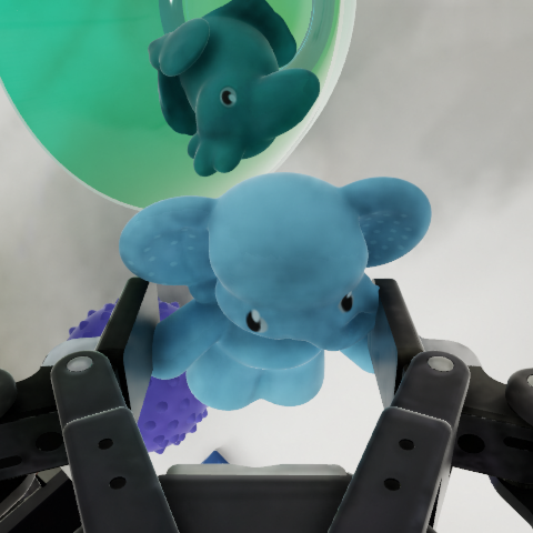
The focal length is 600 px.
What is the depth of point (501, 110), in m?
0.239
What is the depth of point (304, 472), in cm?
10.0
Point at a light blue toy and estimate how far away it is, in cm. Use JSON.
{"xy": [269, 311], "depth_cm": 14.2}
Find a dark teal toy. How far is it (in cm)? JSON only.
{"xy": [215, 77], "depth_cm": 22.1}
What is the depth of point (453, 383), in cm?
11.6
